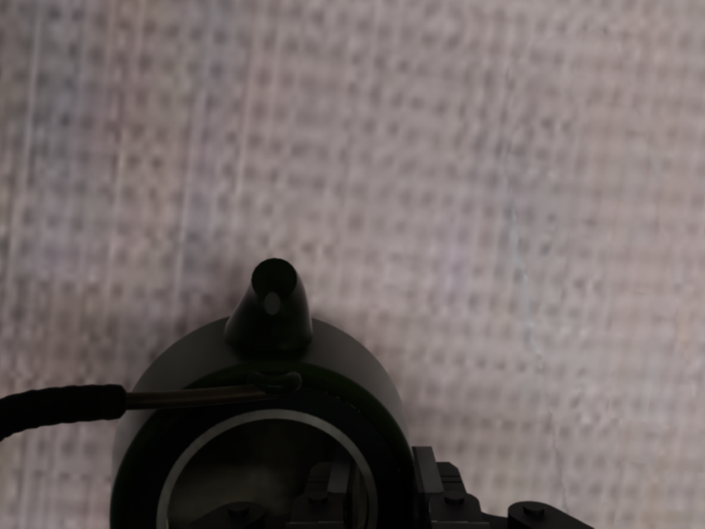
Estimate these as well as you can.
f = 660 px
> The spot at pixel column 244, row 492 is how far from the camera?
The scene depth at the spot at pixel column 244, row 492 is 231 mm.
> How far into the scene is the spot at pixel column 374, row 172, counting from the camera?
From where the picture was taken, the spot at pixel column 374, row 172 is about 246 mm away.
> I need to know: is the spot at pixel column 541, row 328 over 100 mm from the camera?
yep
> Tell me if the spot at pixel column 434, row 356 is nearer to the camera than 500 mm.
yep
